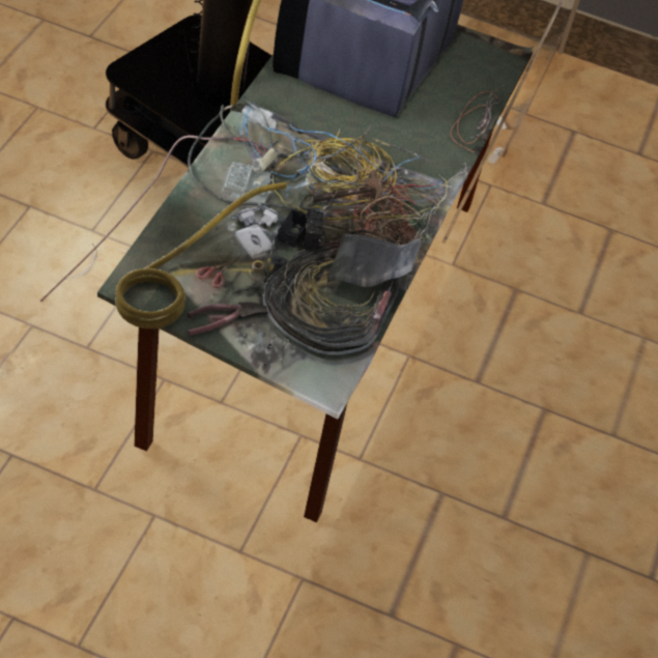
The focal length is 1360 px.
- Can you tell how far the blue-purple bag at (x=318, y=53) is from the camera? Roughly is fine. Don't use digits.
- Four hundred twenty-six centimetres
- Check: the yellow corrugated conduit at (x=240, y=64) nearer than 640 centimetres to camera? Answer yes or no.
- Yes
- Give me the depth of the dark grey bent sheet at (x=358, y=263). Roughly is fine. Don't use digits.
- Three hundred eighty-one centimetres
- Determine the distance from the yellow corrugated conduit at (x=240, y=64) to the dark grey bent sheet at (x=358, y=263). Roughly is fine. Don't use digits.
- Ninety centimetres
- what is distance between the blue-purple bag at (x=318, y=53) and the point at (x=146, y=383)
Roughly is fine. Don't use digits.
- One hundred seventeen centimetres
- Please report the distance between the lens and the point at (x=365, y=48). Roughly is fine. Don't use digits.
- Four hundred sixteen centimetres
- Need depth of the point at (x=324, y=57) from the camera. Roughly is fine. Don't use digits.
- Four hundred twenty-six centimetres
